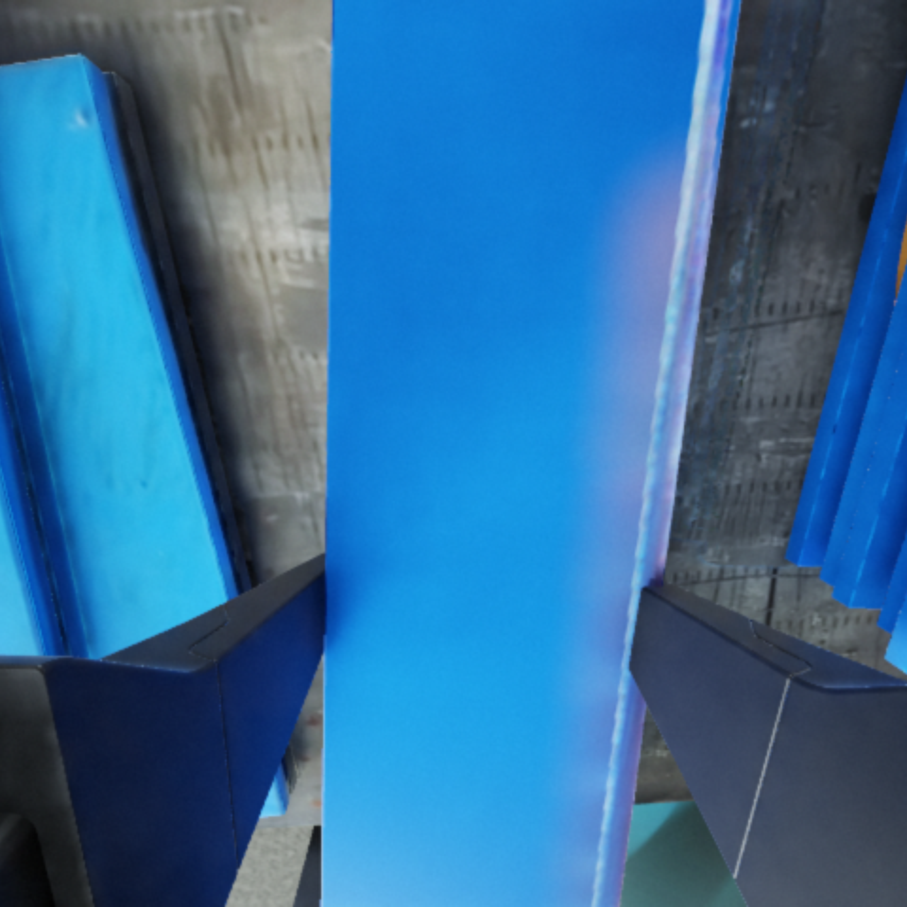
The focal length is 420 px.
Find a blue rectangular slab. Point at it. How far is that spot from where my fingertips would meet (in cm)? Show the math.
Where the fingertips would meet: pixel (464, 578), depth ≈ 10.9 cm
Blue rectangular slab: pixel (97, 308), depth ≈ 13.5 cm
Forward = object depth − fingertip depth = 13.5 − 10.9 = 2.6 cm
Right of the fingertips ≈ -11.7 cm
Down from the fingertips ≈ -7.8 cm
Total distance = √(forward² + right² + down²) = √(2.6² + (-11.7)² + (-7.8)²) = 14.3 cm
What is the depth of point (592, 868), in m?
0.107
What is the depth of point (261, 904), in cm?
111.6
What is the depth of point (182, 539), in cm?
15.5
